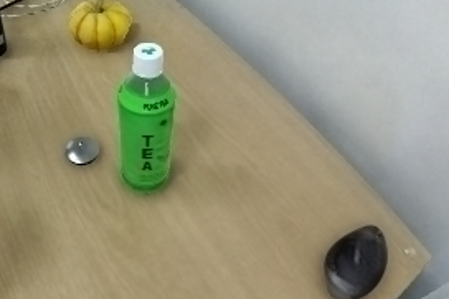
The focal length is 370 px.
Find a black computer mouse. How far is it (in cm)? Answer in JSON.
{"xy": [362, 258], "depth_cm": 39.8}
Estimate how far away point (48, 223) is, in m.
0.444
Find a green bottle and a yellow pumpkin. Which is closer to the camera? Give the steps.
Green bottle: at (147, 131), depth: about 40.3 cm
Yellow pumpkin: at (85, 25), depth: about 65.9 cm
Depths: 40.3 < 65.9
Closer to the camera: green bottle
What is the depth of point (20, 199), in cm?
46.4
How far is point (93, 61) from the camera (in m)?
0.678
